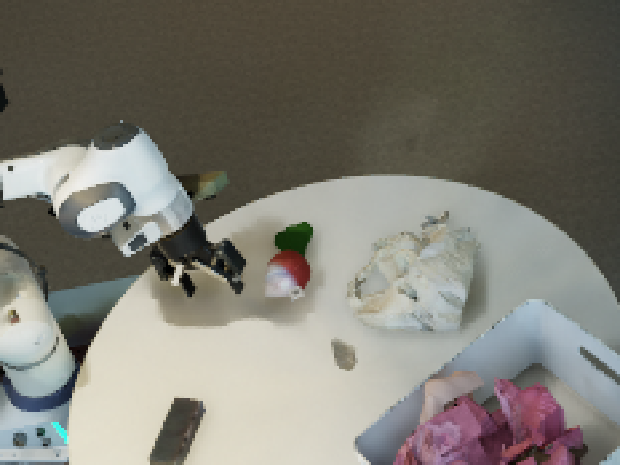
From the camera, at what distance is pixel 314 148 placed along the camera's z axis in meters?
4.591

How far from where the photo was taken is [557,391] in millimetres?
2512

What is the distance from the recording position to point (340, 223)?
2852 mm

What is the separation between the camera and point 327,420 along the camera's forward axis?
256.7cm

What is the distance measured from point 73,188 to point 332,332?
526mm

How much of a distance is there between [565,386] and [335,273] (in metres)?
0.471

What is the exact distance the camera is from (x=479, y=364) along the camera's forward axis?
2450 millimetres

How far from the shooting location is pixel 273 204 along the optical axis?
9.565 ft

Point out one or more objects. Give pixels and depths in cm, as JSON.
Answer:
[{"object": "plush radish", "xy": [284, 281], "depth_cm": 270.5}, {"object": "peach cloth", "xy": [436, 391], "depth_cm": 234.3}, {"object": "black eraser block", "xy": [175, 452], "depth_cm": 254.8}]

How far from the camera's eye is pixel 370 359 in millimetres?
2634

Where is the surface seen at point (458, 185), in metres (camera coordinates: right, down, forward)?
(0.261, -0.083, 2.858)

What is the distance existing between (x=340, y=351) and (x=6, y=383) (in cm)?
58.3

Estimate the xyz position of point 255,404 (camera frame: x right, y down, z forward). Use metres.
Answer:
(-0.088, 0.277, 2.618)

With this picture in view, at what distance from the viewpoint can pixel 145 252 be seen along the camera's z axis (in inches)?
175.08

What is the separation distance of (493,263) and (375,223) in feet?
0.771

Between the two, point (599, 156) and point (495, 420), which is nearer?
point (495, 420)
